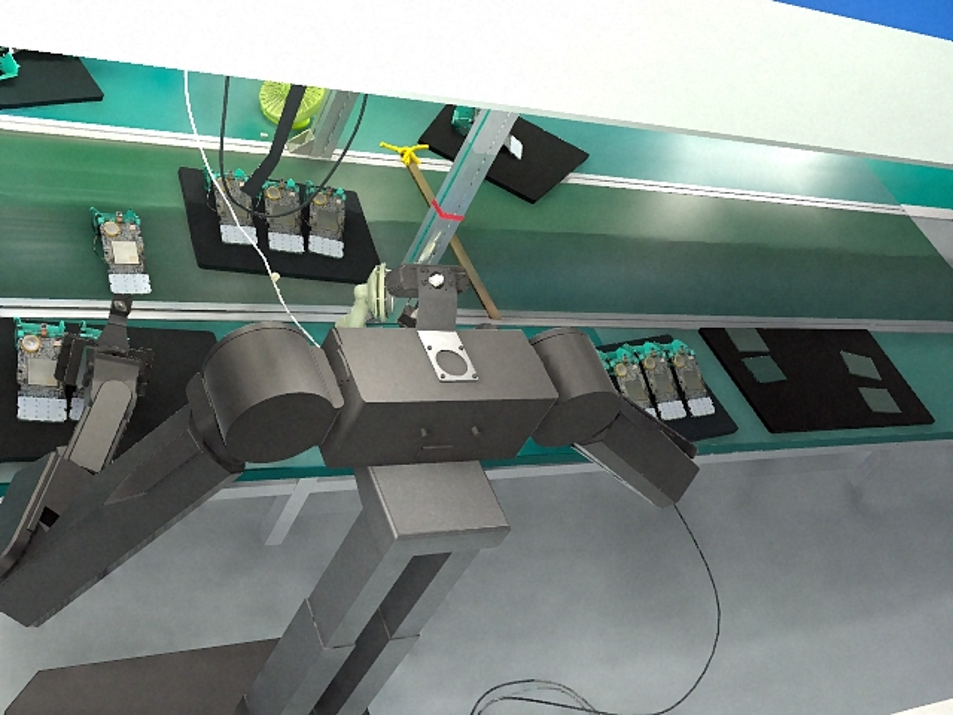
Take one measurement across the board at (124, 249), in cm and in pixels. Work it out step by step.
Physical span ~ 6.7 cm
Edges: (104, 253), (144, 246)
Span in the image = sqrt((144 - 104)**2 + (253 - 246)**2) = 41 px
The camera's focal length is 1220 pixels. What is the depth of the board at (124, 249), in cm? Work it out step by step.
Depth = focal length * physical span / span in the image = 1220 * 6.7 / 41 = 199.4 cm
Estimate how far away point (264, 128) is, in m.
2.441
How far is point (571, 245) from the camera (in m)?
2.631
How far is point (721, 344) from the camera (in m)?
2.596
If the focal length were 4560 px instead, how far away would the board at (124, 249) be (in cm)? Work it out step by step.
Depth = focal length * physical span / span in the image = 4560 * 6.7 / 41 = 745.2 cm
